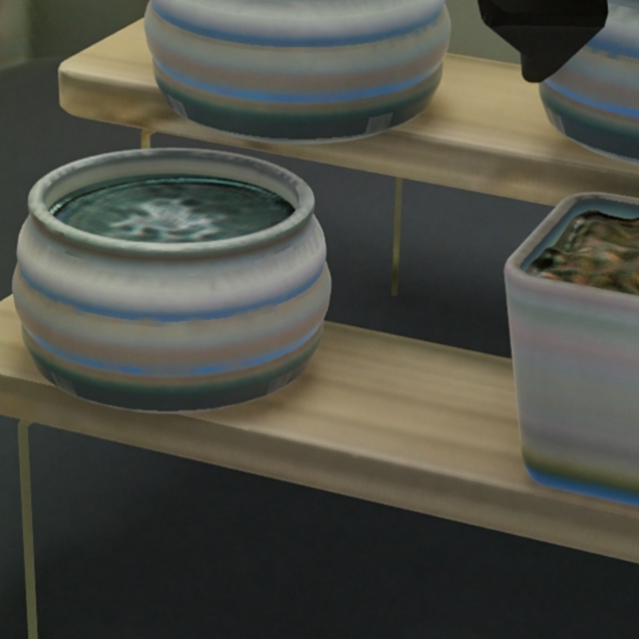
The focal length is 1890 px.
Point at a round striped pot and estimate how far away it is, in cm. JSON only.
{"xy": [152, 289], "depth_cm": 35.6}
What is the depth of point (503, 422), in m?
0.379
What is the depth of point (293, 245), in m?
0.371
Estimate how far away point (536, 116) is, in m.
0.408
